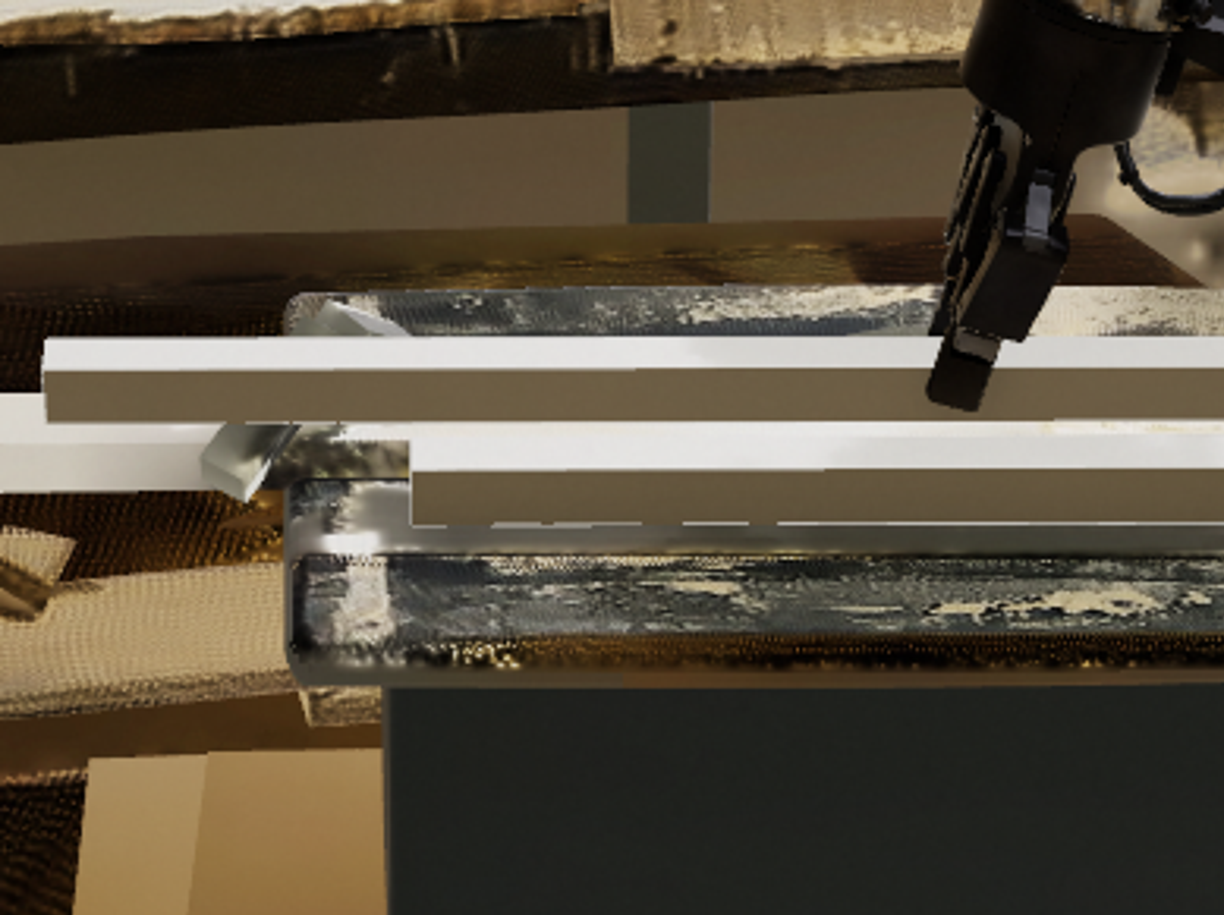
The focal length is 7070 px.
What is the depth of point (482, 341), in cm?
278.0
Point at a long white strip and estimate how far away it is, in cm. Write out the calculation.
Pixel: (646, 378)
Endpoints: (860, 337), (860, 420)
Size in the image = 420 − 337 = 83 px
Real size ≈ 3.3 cm
Distance from the camera = focal length × real size ÷ size in the image = 7070 × 3.3 ÷ 83 = 281.1 cm
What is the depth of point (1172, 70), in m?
2.721
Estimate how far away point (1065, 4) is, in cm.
267.4
